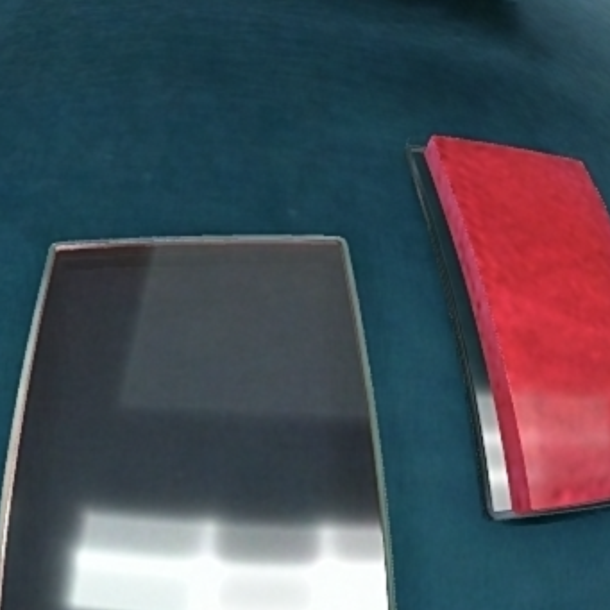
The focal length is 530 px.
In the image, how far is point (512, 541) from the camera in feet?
0.38

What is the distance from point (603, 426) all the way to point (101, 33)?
232 mm

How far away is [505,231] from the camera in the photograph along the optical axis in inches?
5.95

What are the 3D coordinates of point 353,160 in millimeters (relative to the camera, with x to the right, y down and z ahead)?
(17, -48, 170)

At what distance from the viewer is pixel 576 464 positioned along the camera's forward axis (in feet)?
0.38

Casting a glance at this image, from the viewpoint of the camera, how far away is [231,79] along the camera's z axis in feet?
0.60

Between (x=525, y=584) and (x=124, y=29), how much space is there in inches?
9.60

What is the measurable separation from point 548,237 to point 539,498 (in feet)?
0.27

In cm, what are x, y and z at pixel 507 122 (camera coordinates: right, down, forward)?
(8.4, -7.5, 19.9)

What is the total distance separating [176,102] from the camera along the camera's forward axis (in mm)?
173

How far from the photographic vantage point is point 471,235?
0.15 m

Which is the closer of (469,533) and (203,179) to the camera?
(469,533)

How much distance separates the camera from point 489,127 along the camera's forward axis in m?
0.19

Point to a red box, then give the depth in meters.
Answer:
(542,406), 0.123 meters

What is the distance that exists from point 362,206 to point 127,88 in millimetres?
96

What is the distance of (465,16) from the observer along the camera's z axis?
0.808 ft
